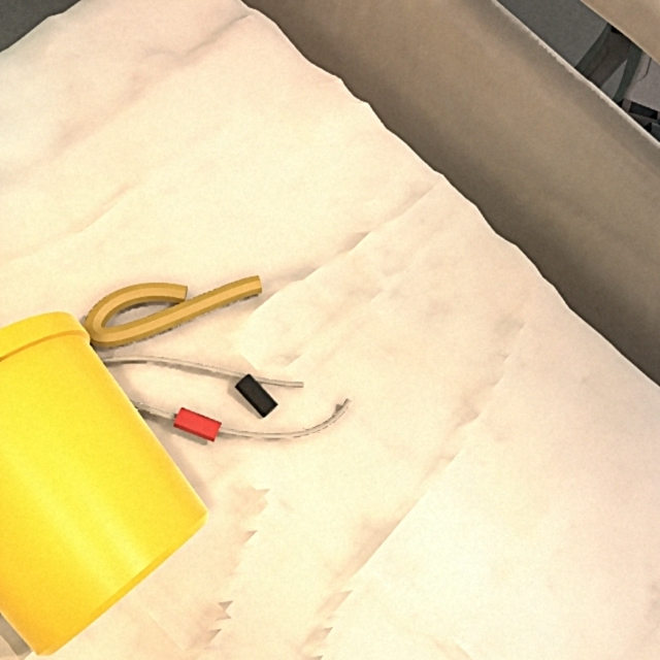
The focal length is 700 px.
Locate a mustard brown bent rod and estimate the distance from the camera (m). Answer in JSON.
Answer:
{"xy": [143, 294], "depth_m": 0.480}

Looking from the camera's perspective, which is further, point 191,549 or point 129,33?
point 129,33

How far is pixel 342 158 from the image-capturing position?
1.881 feet

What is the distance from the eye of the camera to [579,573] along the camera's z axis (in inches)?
19.23

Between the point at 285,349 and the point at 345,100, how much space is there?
8.81 inches

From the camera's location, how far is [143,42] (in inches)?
22.34

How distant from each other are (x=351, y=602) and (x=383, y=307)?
20.9 cm

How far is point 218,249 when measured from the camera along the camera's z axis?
1.716ft

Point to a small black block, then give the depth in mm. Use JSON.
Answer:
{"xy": [261, 402], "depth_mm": 472}

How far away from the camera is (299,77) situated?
0.59 metres

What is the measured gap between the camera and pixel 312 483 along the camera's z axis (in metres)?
0.48

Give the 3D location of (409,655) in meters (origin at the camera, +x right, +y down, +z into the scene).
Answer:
(0.052, 0.212, 0.458)

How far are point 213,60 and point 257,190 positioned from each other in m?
0.11

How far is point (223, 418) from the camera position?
1.578ft

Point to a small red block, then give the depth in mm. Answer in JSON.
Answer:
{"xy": [182, 421], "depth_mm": 457}

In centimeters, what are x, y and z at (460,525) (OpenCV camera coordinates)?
(9.0, 13.5, 48.6)

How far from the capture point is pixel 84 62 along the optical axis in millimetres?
545

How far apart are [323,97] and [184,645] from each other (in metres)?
0.42

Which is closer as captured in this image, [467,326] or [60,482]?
[60,482]
